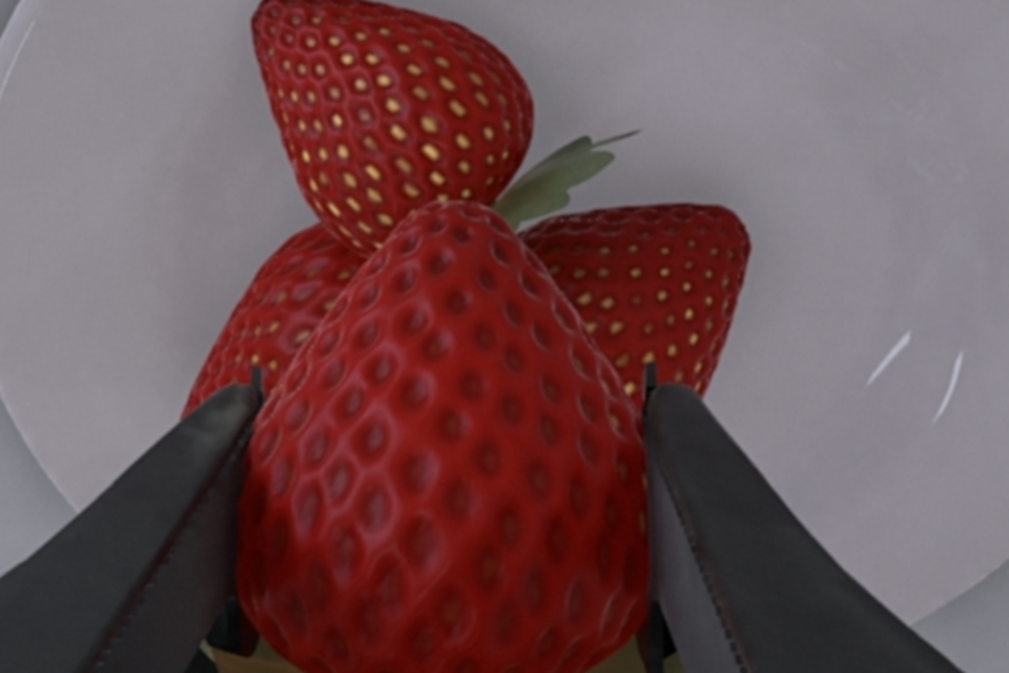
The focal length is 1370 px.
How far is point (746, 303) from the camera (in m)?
0.189
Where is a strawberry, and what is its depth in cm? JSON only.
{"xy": [444, 103], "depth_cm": 14.6}
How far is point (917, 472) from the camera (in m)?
0.198
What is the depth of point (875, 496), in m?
0.201
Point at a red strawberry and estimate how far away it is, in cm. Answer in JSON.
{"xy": [438, 597], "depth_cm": 9.3}
